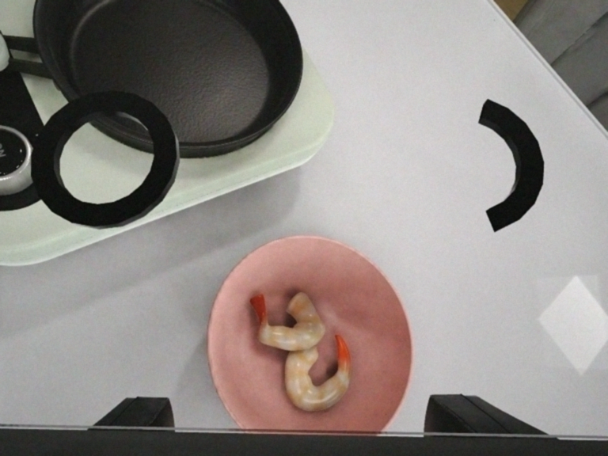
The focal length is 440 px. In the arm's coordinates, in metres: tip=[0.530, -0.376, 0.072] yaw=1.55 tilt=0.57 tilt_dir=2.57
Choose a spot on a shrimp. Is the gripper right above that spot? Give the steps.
Shrimp: at (311, 333)
Where the gripper would land: (226, 411)
Gap right in the image ≈ 0.058 m
Gap up in the image ≈ 0.046 m
Image right, in the arm's axes = (cos(yaw), sin(yaw)) = (cos(1.55), sin(1.55)) = (0.021, 1.000)
Image up, in the arm's axes = (-sin(yaw), cos(yaw)) = (-1.000, 0.021)
Move = gap right * image right + gap up * image up = 0.058 * (0.021, 1.000) + 0.046 * (-1.000, 0.021) = (-0.045, 0.059) m
Target = tip + move = (0.530, -0.376) + (-0.045, 0.059) = (0.485, -0.317) m
Length of the move = sqrt((-0.045)^2 + 0.059^2) = 0.074 m
Lined up (within 0.02 m)? 0.074 >= 0.02, so no
